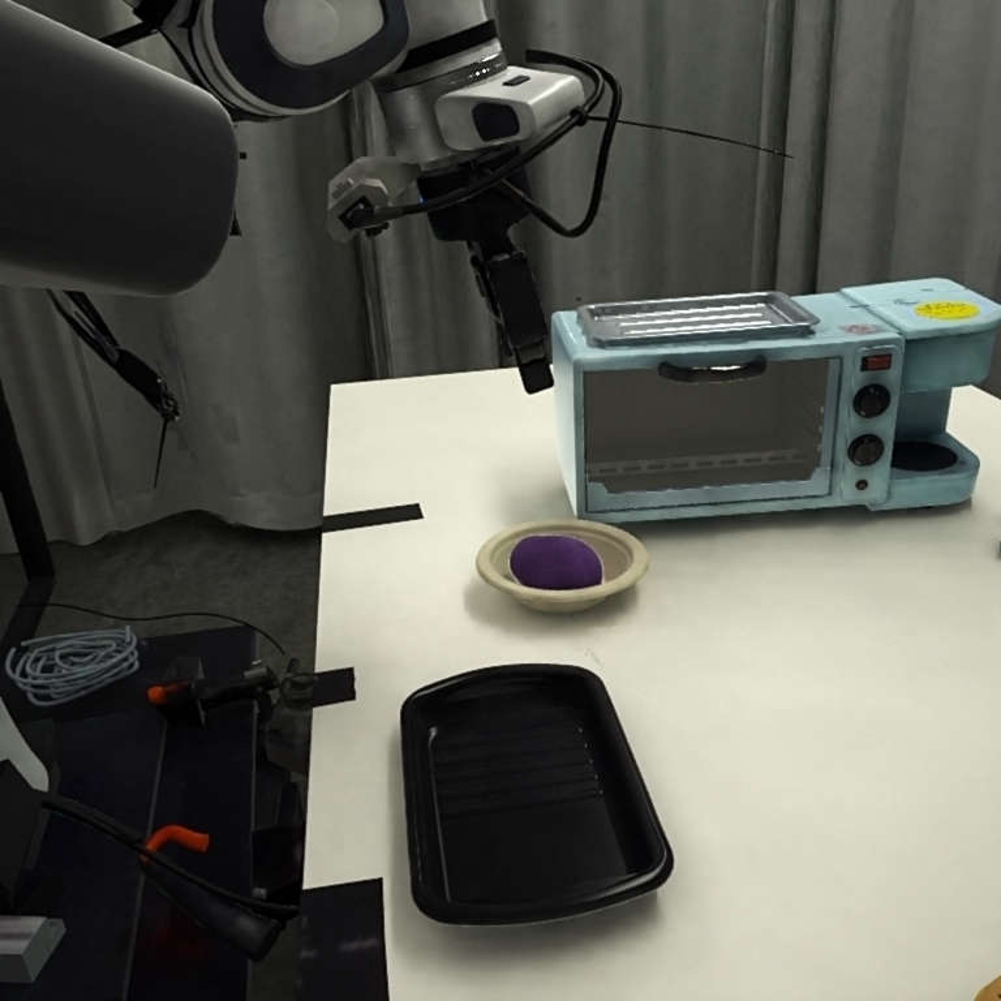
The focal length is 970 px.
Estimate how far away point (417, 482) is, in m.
1.18
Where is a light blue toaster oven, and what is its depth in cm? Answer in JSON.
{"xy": [720, 441], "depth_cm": 95.4}
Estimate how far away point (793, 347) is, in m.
0.92
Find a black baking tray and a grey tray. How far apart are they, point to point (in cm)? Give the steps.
Black baking tray: pixel (578, 808), depth ≈ 64.7 cm
Grey tray: pixel (752, 310), depth ≈ 103.7 cm
Difference in the image plane ≈ 46.2 cm
Depth difference = 103.7 − 64.7 = 39.0 cm
Straight-line distance = √(difference in the image plane² + depth difference²) = √(46.2² + 39.0²) = 60.5 cm
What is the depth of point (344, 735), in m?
0.74
